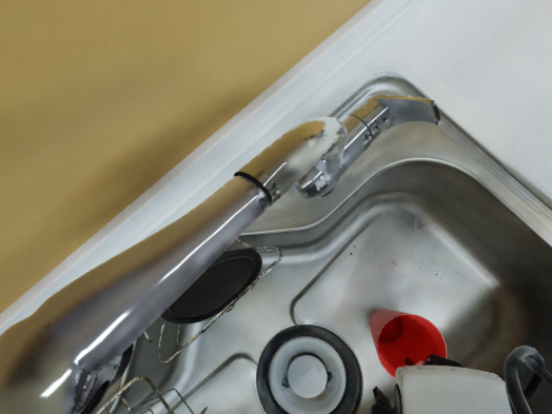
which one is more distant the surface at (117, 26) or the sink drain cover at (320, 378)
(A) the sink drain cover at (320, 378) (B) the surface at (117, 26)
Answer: (A)
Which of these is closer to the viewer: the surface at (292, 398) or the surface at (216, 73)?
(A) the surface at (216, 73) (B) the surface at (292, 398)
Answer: (A)
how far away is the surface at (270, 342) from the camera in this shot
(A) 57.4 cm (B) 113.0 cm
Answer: (A)
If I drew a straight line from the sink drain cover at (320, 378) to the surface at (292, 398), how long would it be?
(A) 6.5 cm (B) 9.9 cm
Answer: (A)
